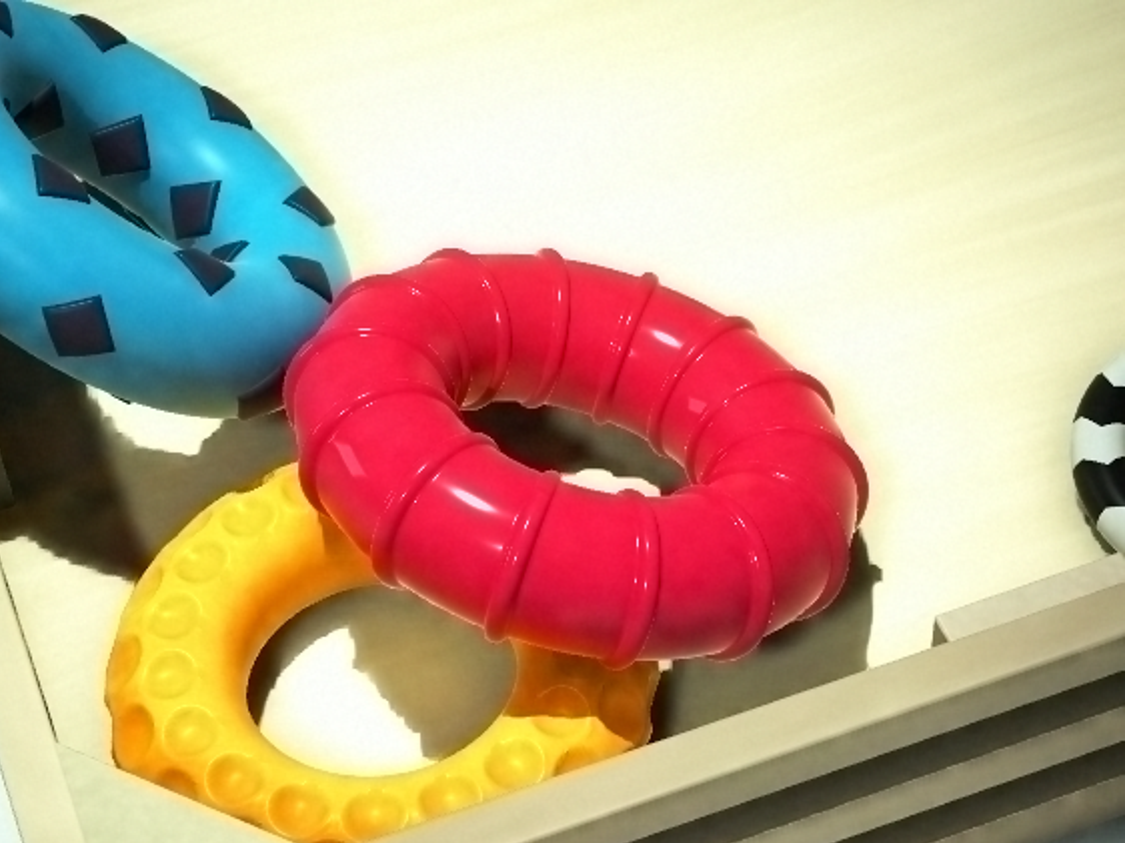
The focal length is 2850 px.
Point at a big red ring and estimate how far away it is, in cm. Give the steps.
Location: (649, 375)
Edges: (284, 386), (858, 527)
Apparent size = √((858 − 284)² + (527 − 386)²) = 591 px
Real size ≈ 9.3 cm
Distance from the camera = focal length × real size / apparent size = 2850 × 9.3 / 591 = 44.8 cm
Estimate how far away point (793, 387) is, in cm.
46.7
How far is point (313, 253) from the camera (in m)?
0.489
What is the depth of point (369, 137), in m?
0.548
